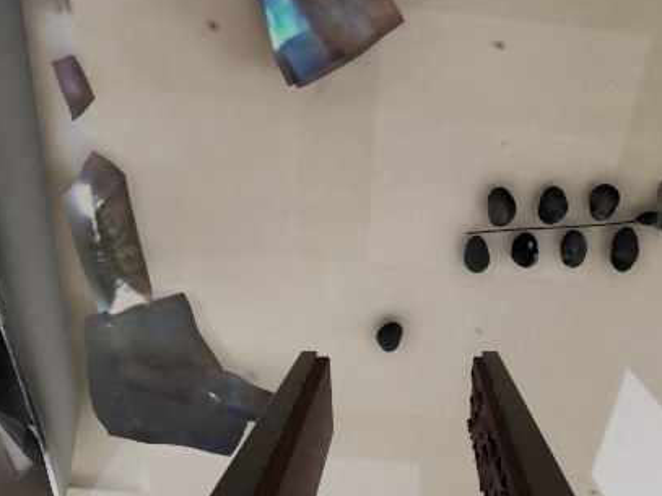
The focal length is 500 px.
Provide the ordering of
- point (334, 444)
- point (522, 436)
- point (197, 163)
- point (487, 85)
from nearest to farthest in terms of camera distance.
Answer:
point (522, 436), point (487, 85), point (197, 163), point (334, 444)

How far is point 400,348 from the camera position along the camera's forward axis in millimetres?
256

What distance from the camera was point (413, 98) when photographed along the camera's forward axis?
21.4 cm

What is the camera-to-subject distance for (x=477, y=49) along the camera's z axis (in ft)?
0.669

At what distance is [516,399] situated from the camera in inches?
3.24

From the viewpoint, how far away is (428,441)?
0.899 ft

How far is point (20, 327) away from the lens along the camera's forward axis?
0.229 metres

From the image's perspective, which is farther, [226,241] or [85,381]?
[85,381]

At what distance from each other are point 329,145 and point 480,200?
7.2cm

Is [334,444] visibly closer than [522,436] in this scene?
No

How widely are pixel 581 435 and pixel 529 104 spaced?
18.5 cm

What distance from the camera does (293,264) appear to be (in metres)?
0.248

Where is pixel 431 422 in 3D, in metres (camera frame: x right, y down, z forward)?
(0.059, 0.099, 0.269)

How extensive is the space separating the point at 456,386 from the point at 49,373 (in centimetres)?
19.8

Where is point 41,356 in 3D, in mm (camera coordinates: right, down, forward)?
(-126, 51, 245)

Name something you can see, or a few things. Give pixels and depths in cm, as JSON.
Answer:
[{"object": "dark grey scrap", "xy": [152, 381], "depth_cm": 27.0}, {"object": "shiny grey-brown scrap", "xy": [96, 246], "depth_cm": 25.4}]

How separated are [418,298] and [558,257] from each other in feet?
0.232

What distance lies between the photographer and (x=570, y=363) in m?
0.244
